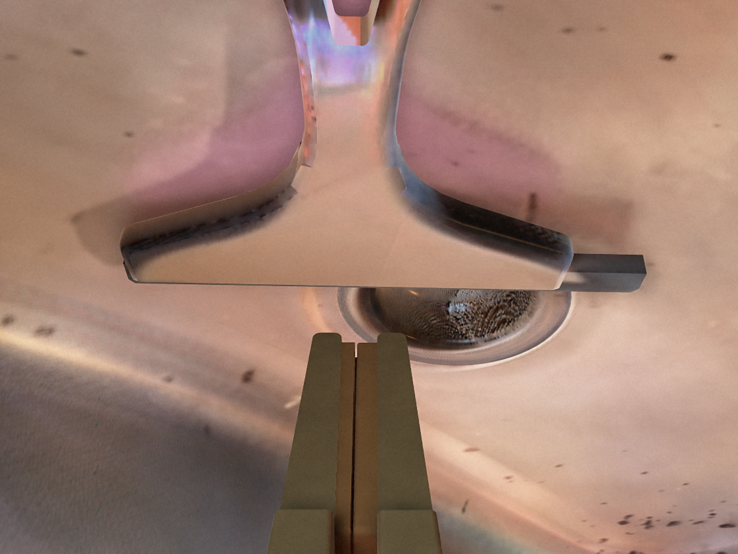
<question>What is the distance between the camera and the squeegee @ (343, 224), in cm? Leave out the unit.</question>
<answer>30.5</answer>
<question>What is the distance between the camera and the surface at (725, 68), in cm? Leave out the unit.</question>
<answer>28.2</answer>
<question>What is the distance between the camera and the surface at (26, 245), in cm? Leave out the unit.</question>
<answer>34.9</answer>
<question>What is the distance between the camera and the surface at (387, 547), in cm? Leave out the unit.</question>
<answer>11.7</answer>
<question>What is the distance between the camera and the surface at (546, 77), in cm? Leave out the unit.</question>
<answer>28.9</answer>
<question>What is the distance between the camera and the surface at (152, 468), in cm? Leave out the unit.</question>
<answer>39.6</answer>
